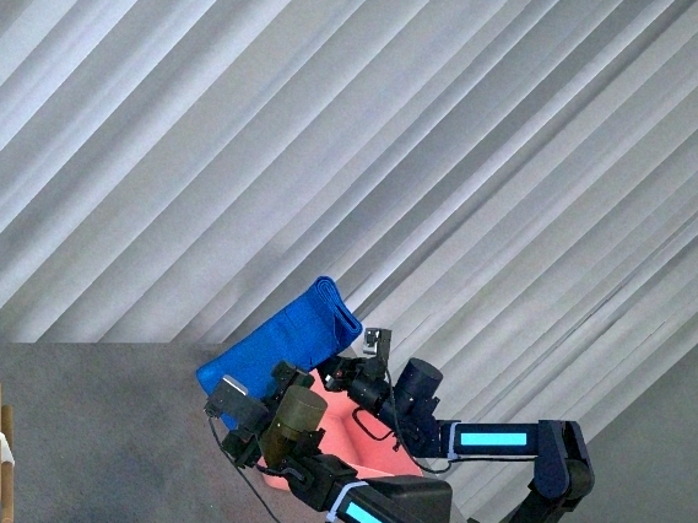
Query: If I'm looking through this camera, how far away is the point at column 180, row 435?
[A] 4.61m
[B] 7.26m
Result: [A]
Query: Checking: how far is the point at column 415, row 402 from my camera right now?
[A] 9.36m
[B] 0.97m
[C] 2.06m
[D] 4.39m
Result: [D]
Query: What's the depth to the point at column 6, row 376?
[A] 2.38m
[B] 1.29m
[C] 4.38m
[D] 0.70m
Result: [C]
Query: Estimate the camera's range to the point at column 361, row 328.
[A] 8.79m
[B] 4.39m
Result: [B]
